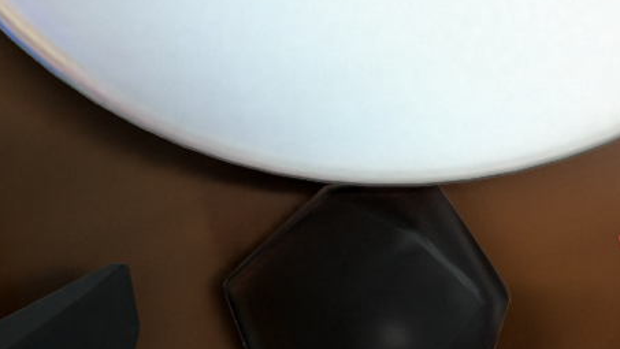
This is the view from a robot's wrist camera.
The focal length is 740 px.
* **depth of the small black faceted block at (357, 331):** 0.130 m
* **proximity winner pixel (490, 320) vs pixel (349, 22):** Pixel (349, 22)
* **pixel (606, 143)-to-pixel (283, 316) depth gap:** 0.021 m
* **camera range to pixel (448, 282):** 0.127 m
